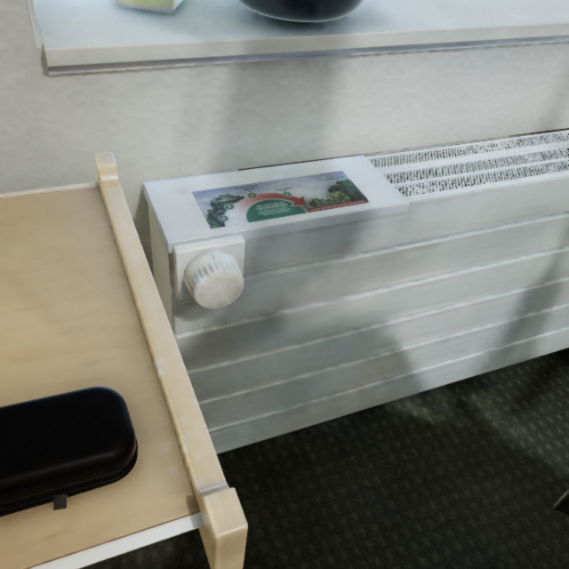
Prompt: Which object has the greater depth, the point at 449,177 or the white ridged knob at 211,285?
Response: point at 449,177

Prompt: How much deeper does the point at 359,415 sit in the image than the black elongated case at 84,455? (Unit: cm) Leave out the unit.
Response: 91.8

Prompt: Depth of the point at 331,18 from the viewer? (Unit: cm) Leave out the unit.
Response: 64.2

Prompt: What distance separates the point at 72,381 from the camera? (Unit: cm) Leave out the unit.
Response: 37.0

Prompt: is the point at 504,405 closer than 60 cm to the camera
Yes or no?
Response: No

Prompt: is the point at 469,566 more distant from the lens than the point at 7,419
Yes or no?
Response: Yes

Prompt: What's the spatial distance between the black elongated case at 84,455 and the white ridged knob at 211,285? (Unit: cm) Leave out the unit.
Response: 32.3

